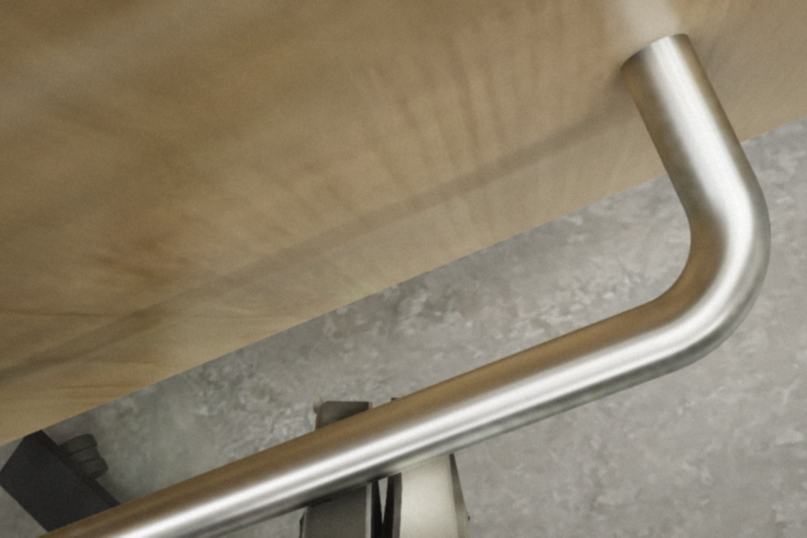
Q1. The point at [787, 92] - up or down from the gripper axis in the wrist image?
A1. up

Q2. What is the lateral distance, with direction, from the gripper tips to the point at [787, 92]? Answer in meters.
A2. right 0.064

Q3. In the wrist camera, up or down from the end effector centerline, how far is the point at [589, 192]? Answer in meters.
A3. up 0.023

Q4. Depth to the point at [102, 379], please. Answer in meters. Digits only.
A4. 0.143

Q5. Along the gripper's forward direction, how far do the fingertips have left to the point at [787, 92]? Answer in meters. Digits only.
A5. 0.035

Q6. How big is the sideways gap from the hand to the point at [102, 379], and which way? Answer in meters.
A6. left 0.051

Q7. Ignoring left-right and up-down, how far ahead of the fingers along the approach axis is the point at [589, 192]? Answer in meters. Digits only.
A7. 0.047

